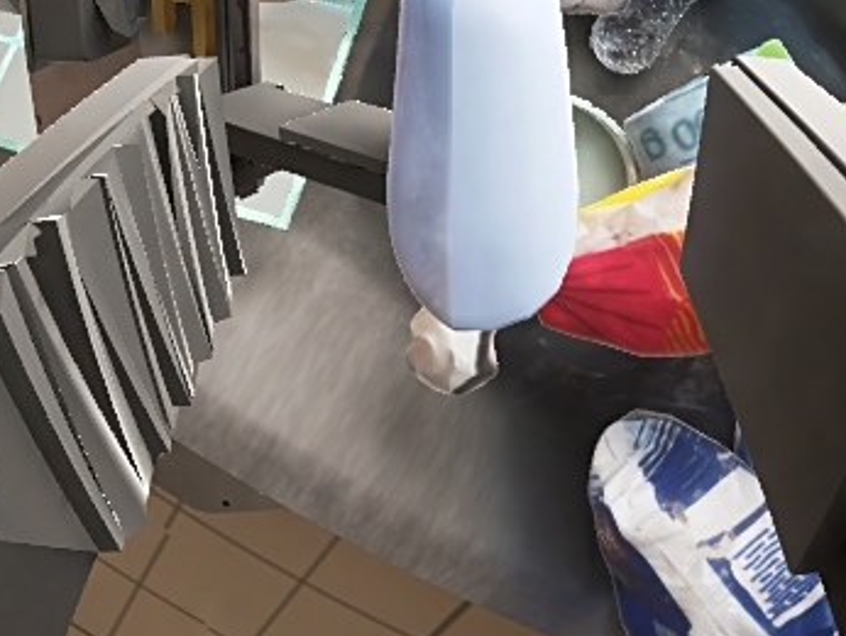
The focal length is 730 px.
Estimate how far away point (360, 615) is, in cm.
154.0
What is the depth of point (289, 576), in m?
1.51
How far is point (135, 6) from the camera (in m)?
0.15
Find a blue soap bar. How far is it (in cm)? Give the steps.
Position in the image: (502, 243)
Edge pixels: (394, 95), (569, 95)
Size in pixels = 569 - 394 = 175 px
Actual size ≈ 2.6 cm
Depth = focal length · actual size / size in pixels = 730 · 2.6 / 175 = 10.8 cm
